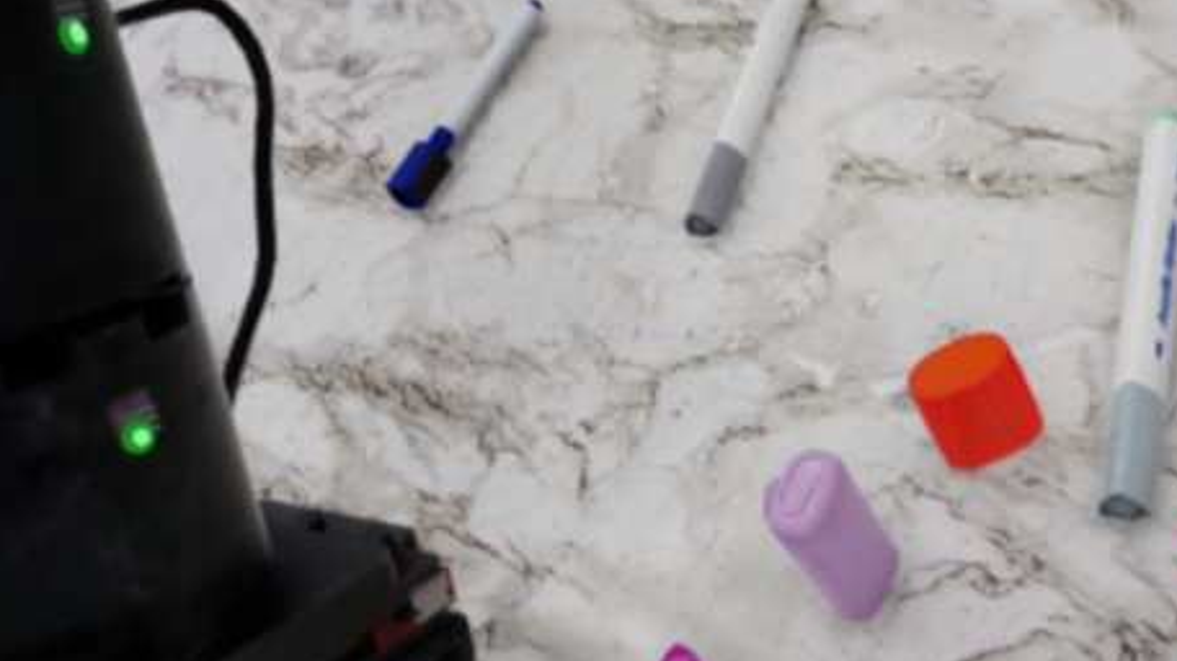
What width must the gripper clear to close on the red-orange highlighter cap located at 984,416? (in cm) Leave out the unit.
2.6
Looking at this photo, what's the depth of the grey capped white pen located at 1170,213? (in cm) Leave out the unit.
35.2
The red-orange highlighter cap located at 984,416 — depth? (in cm) Leave out the unit.
33.0
distance from camera to the light purple cylinder located at 840,556? (in cm) Leave out the unit.
31.4
